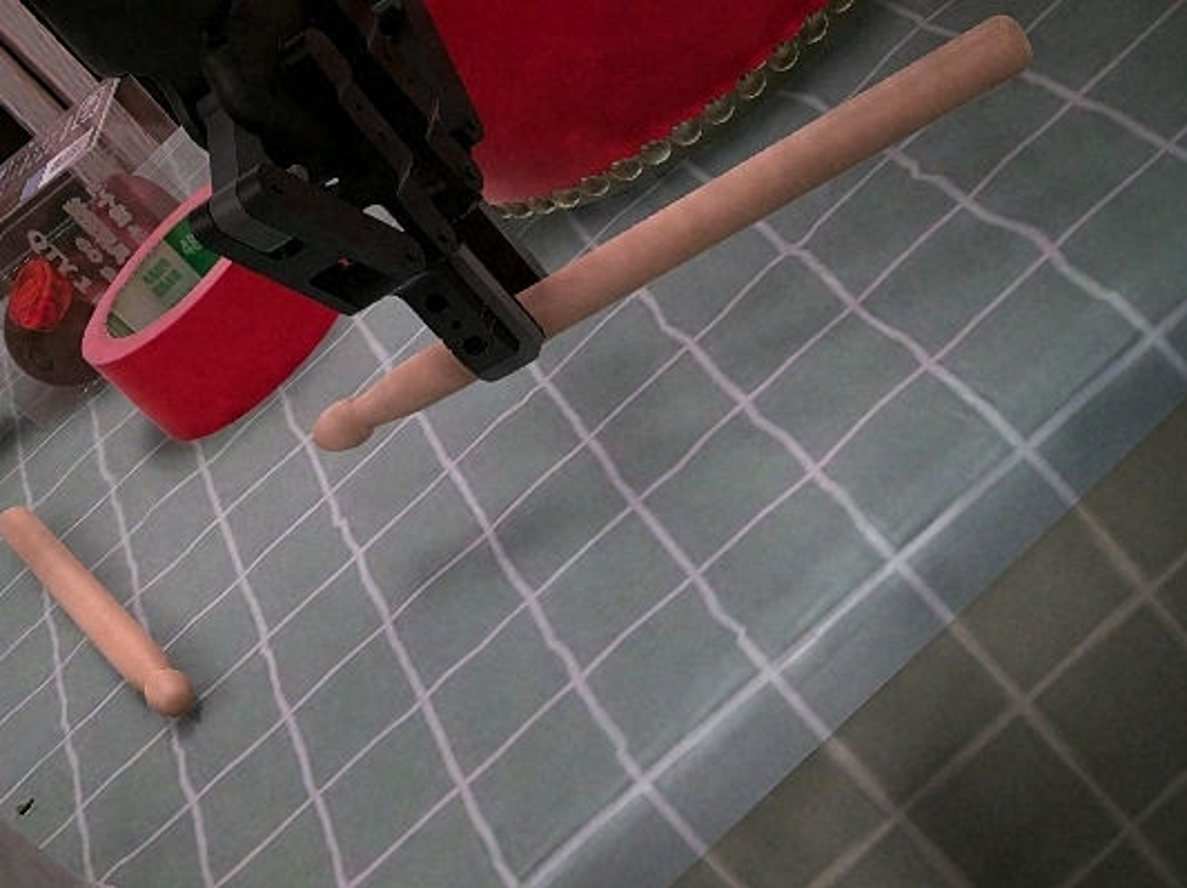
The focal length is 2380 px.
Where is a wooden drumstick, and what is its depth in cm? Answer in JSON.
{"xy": [778, 176], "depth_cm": 59.5}
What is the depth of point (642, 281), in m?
0.62
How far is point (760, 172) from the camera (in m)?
0.60
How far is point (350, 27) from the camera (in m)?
0.61
